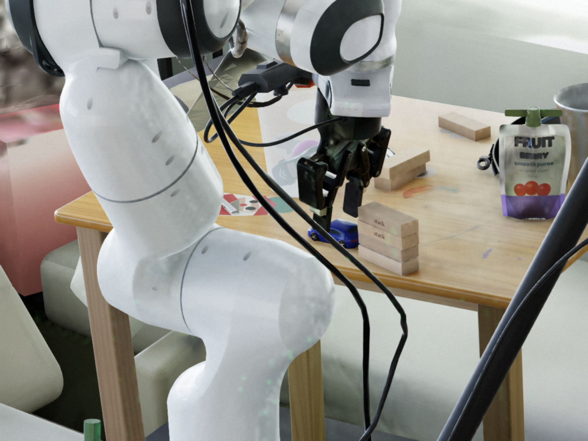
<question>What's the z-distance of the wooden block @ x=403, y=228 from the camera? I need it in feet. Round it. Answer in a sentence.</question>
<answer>It's roughly 8 feet from the lens.</answer>
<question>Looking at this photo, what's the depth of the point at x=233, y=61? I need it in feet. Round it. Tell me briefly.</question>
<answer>Approximately 13 feet.</answer>
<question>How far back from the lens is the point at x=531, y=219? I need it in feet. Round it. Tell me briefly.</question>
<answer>About 9 feet from the camera.</answer>
